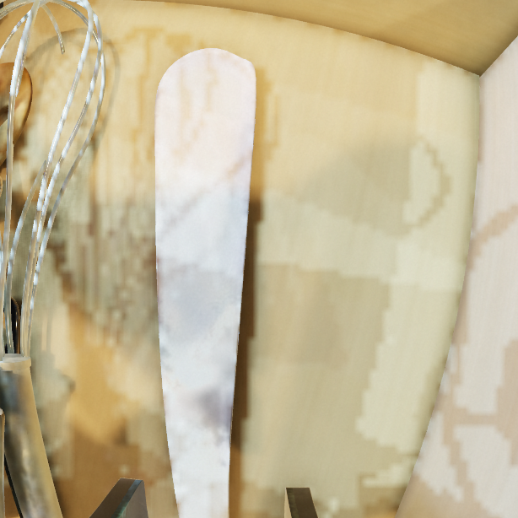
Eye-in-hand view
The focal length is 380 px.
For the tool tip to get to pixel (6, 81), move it 0.10m to the left, 0.16m up and 0.02m forward.
